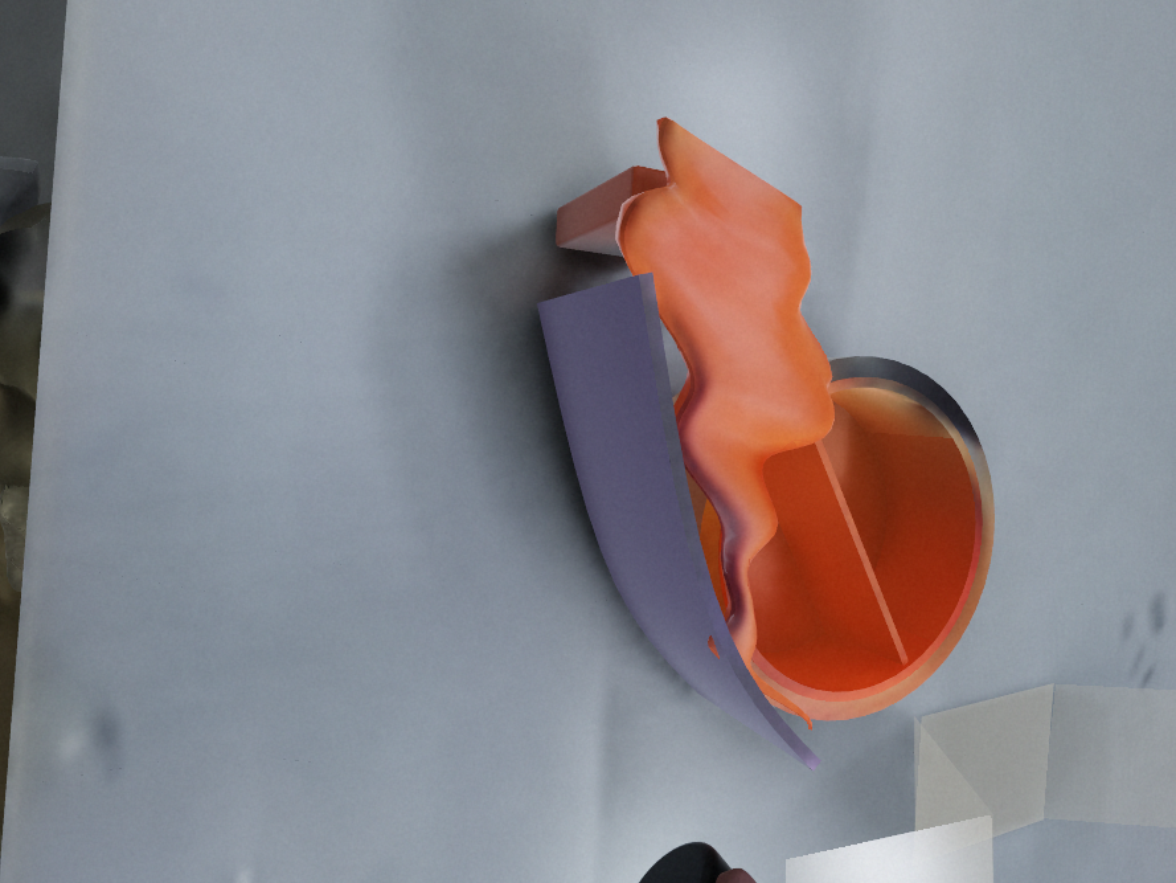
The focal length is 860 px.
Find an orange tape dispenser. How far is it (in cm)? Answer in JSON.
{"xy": [705, 515], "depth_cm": 19.3}
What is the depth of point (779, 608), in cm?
24.6
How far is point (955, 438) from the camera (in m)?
0.222
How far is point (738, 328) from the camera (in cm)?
17.9
